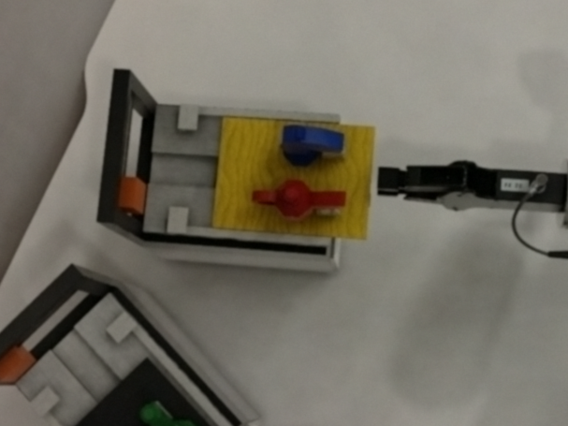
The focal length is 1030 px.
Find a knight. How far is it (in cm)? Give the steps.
Location: (313, 141)
Edge pixels: (279, 144), (343, 149)
Size in the image = sqrt((343 - 279)^2 + (149 - 144)^2) = 64 px
Physical size ≈ 5.1 cm
Depth = focal length * physical size / size in the image = 1030 * 5.1 / 64 = 82.1 cm
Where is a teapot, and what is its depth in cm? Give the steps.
Location: (296, 198)
Edge pixels: (253, 191), (331, 209)
Size in the image = sqrt((331 - 253)^2 + (209 - 191)^2) = 80 px
Physical size ≈ 6.5 cm
Depth = focal length * physical size / size in the image = 1030 * 6.5 / 80 = 83.7 cm
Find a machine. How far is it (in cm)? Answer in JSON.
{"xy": [180, 171], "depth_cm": 89.4}
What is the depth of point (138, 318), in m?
0.895
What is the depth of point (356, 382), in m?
1.009
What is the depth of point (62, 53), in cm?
103.8
